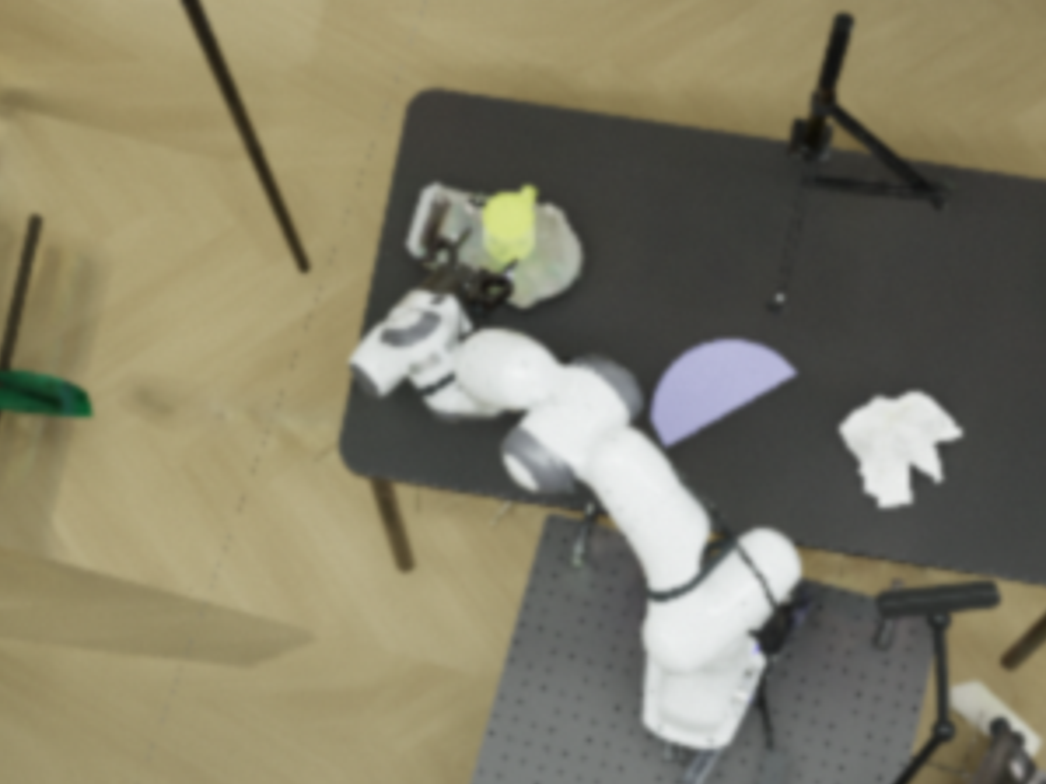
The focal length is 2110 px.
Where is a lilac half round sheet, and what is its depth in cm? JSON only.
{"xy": [708, 386], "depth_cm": 347.9}
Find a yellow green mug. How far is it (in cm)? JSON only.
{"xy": [509, 239], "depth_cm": 343.3}
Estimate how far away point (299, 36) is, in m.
4.470
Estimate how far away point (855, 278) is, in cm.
353.3
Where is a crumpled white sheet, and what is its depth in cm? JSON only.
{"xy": [890, 428], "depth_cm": 341.7}
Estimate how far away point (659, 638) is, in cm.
292.1
